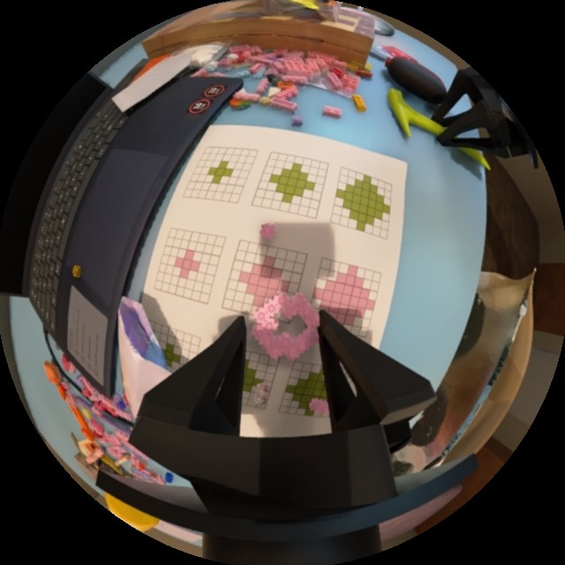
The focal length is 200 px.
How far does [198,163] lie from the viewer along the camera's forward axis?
12.0cm

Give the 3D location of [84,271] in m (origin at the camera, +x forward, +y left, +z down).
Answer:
(0.113, 0.176, -0.010)

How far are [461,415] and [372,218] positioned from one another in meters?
0.190

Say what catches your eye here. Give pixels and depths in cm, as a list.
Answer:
- pink block assembly (274,350): 11.2 cm

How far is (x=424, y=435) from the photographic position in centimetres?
12.7

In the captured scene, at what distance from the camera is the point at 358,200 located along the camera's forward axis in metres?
0.122

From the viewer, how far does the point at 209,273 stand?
12.2 centimetres

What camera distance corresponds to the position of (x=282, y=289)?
123 mm

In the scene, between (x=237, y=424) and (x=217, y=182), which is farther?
(x=217, y=182)

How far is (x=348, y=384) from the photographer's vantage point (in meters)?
0.089

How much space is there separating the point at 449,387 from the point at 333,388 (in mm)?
151

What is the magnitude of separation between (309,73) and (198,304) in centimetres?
22.4

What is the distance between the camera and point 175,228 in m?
0.121

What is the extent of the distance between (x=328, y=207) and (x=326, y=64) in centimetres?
16.7

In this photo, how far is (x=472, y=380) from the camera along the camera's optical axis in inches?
4.09

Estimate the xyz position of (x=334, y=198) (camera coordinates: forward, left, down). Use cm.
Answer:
(12.2, -3.5, -5.7)

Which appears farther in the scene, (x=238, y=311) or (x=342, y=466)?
(x=238, y=311)
